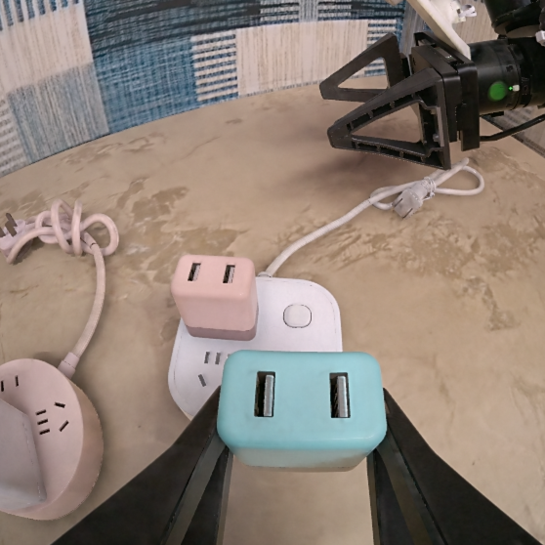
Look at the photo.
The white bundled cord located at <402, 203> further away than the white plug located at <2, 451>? yes
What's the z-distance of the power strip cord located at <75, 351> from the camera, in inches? 8.5 inches.
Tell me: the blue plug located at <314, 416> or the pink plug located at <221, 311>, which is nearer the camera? I'd say the blue plug.
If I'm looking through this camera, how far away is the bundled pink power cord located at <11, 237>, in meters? Maybe 0.277 meters.
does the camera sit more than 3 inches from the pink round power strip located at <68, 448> yes
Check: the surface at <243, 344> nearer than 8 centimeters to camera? no
